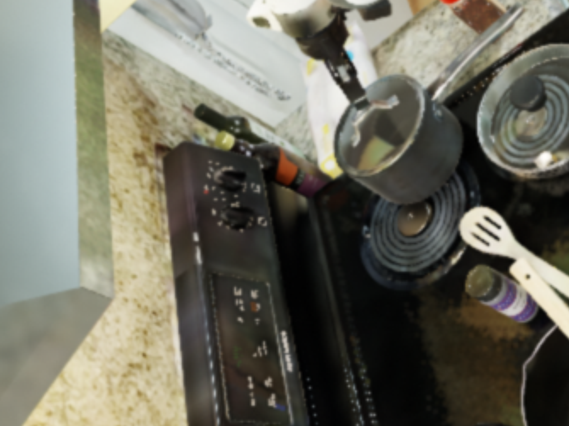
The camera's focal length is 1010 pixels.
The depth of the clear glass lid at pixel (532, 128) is 1.4 m.
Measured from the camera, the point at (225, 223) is 1.5 m away.
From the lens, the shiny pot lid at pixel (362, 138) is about 1.5 m away.
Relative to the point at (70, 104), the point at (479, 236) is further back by 0.7 m.
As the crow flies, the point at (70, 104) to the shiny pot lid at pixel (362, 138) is 0.8 m.
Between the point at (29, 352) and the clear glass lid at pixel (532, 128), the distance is 0.9 m.
